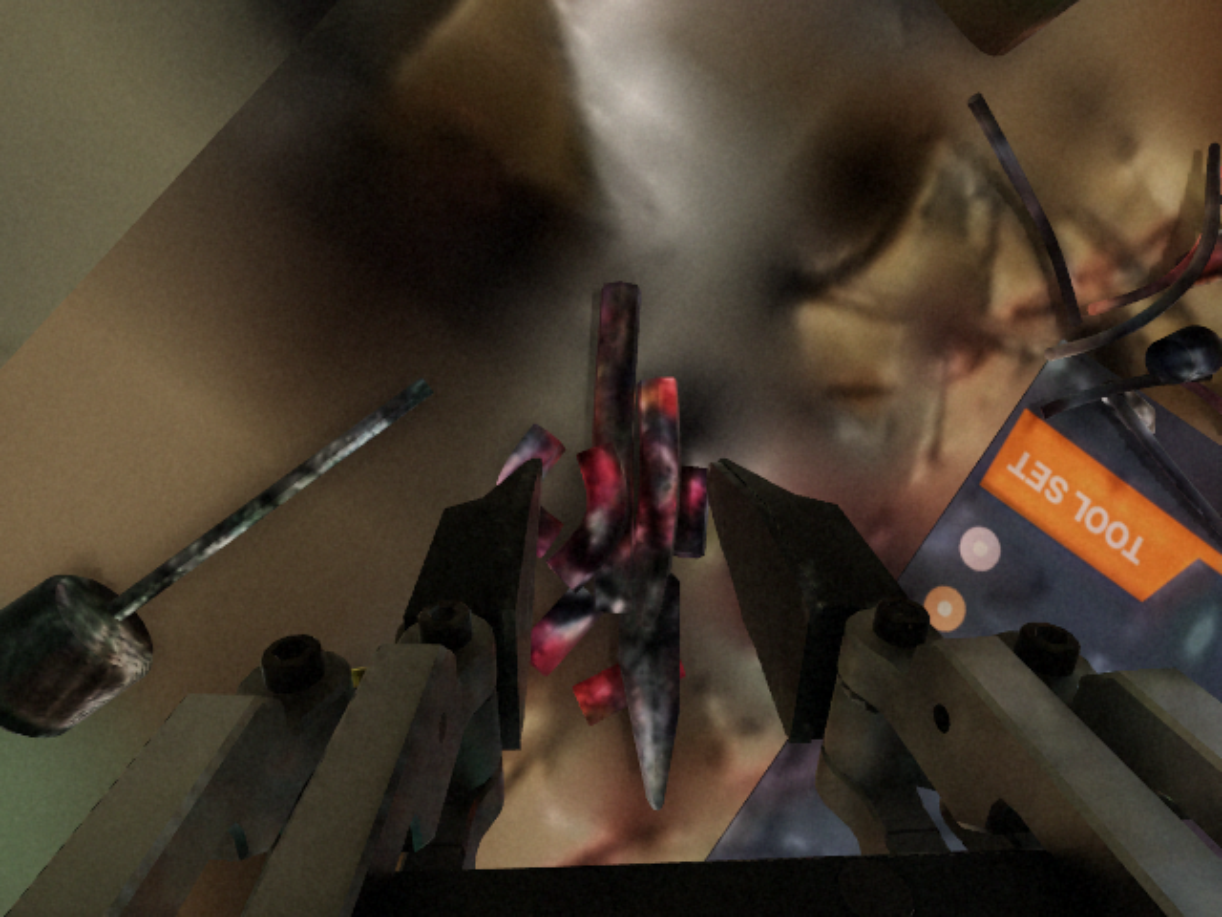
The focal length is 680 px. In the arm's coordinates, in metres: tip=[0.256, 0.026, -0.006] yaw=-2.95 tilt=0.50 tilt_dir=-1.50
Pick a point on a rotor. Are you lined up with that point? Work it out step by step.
Rotor: pixel (84, 635)
Going straight down, the gripper lands at: (591, 492)
Offset right in the image ≈ -0.134 m
Offset up in the image ≈ -0.038 m
Image right, in the arm's axes = (cos(yaw), sin(yaw)) = (cos(-2.95), sin(-2.95)) = (-0.982, -0.190)
Image up, in the arm's axes = (-sin(yaw), cos(yaw)) = (0.190, -0.982)
Move = offset right × image right + offset up × image up = -0.134 × (-0.982, -0.190) + (-0.038) × (0.190, -0.982) = (0.124, 0.063) m
Goal = tip + move = (0.256, 0.026) + (0.124, 0.063) = (0.380, 0.089) m
Distance to move = √(0.124² + 0.063²) = 0.139 m
Lined up (within 0.02 m)? 0.139 ≥ 0.02, so no
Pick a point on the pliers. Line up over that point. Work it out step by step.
Pliers: pixel (644, 642)
Going straight down, the gripper lands at: (591, 492)
Offset right in the image ≈ 0.016 m
Offset up in the image ≈ -0.046 m
Image right, in the arm's axes = (cos(yaw), sin(yaw)) = (cos(-2.95), sin(-2.95)) = (-0.982, -0.190)
Image up, in the arm's axes = (-sin(yaw), cos(yaw)) = (0.190, -0.982)
Move = offset right × image right + offset up × image up = 0.016 × (-0.982, -0.190) + (-0.046) × (0.190, -0.982) = (-0.024, 0.042) m
Goal = tip + move = (0.256, 0.026) + (-0.024, 0.042) = (0.232, 0.068) m
Distance to move = √((-0.024)² + 0.042²) = 0.048 m
Lined up before the move (within 0.02 m)? 0.048 ≥ 0.02, so no
